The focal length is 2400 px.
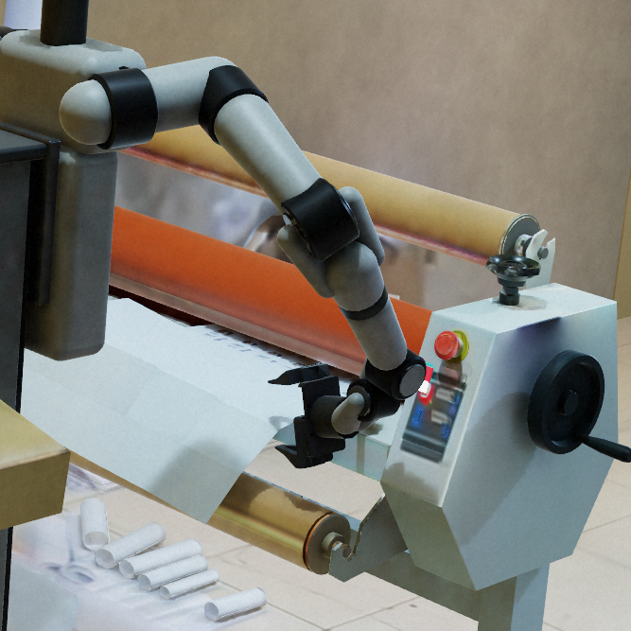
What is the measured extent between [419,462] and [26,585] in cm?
169.8

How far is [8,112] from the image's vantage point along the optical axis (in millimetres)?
3140

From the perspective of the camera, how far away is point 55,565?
4.908 meters

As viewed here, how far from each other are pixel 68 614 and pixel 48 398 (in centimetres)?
120.3

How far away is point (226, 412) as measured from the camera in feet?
11.023

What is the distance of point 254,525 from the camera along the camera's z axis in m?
3.300

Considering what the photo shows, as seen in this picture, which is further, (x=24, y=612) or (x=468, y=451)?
(x=24, y=612)

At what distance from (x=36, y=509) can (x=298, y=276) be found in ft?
2.783

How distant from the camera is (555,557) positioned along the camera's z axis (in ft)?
11.235

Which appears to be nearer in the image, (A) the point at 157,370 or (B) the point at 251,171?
(B) the point at 251,171

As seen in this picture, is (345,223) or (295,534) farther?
(295,534)

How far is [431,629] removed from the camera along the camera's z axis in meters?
4.778

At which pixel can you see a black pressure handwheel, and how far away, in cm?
(509, 270), 327.3 cm

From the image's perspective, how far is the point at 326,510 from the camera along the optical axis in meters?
3.270

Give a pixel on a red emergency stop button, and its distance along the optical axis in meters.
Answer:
(448,344), 3.192 meters

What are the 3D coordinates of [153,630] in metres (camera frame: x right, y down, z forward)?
(-0.314, 0.611, 4.646)

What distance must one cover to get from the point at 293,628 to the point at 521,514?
4.806 feet

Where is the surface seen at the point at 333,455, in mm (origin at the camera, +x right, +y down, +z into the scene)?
(25, 195, 3332)

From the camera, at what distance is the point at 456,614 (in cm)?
486.3
